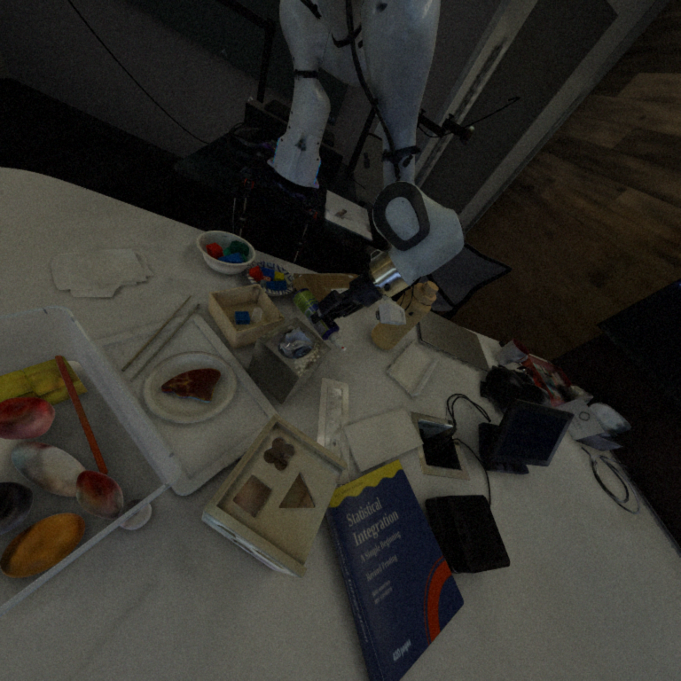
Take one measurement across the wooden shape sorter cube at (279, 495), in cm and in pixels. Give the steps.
Real size ≈ 13.8 cm
Edge pixels: (235, 464), (320, 523)
Size in pixels = √((320 - 235)² + (523 - 464)²) = 103 px
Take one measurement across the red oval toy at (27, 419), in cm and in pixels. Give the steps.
Real size ≈ 5.7 cm
Edge pixels: (27, 397), (27, 438)
Size in pixels = 438 - 397 = 41 px
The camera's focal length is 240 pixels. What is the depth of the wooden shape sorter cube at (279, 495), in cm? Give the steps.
Depth = focal length × real size / size in pixels = 240 × 13.8 / 103 = 32.2 cm
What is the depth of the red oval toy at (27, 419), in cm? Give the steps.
Depth = focal length × real size / size in pixels = 240 × 5.7 / 41 = 33.4 cm
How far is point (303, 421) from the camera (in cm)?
52.8
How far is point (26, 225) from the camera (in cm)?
52.6
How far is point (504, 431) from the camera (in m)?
0.611
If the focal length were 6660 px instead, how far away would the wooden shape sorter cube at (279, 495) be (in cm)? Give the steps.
Depth = focal length × real size / size in pixels = 6660 × 13.8 / 103 = 892.3 cm
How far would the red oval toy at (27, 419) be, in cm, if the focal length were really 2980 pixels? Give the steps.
Depth = focal length × real size / size in pixels = 2980 × 5.7 / 41 = 414.3 cm
